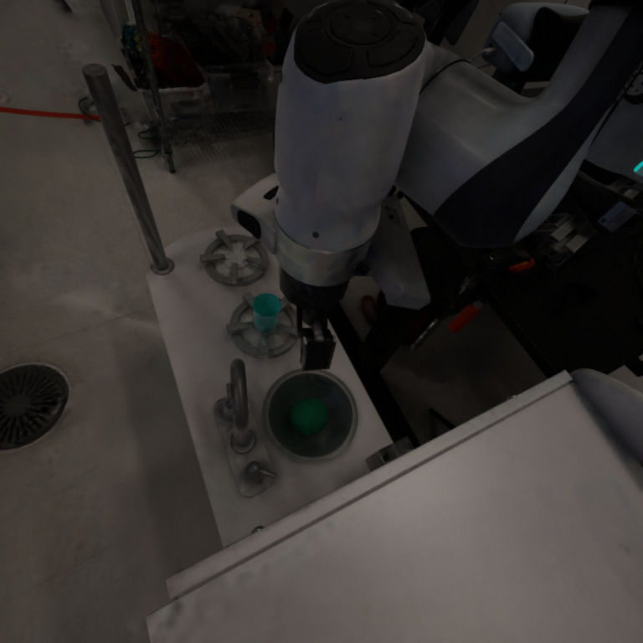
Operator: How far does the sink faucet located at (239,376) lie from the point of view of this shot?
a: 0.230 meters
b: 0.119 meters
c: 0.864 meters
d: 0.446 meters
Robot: d
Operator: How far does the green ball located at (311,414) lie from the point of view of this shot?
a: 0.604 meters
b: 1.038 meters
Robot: a
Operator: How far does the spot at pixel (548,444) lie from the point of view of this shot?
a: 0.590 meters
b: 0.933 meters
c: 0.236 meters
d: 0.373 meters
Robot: c
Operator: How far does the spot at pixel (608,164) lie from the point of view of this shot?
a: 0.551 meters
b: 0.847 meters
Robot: a
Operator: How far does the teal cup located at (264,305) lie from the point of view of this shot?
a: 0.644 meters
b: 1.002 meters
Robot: a
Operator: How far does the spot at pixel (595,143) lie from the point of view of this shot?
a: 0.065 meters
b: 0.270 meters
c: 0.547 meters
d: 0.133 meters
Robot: c
